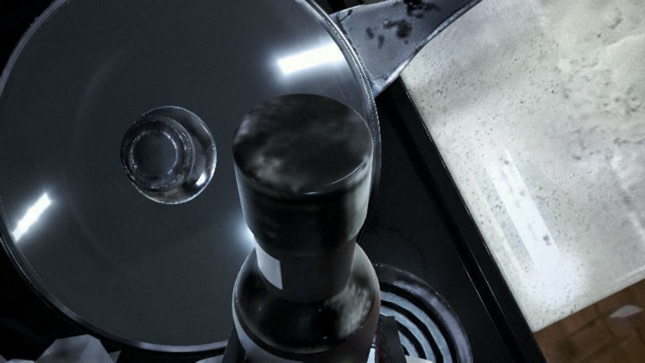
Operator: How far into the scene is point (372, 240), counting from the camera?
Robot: About 0.404 meters from the camera.
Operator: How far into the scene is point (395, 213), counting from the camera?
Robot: About 0.402 meters from the camera.
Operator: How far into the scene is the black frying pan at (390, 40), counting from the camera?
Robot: About 0.322 meters from the camera.
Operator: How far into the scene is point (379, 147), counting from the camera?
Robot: About 0.325 meters from the camera.
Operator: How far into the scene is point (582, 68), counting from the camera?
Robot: About 0.440 meters from the camera.
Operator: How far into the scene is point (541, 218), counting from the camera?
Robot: About 0.446 meters from the camera.
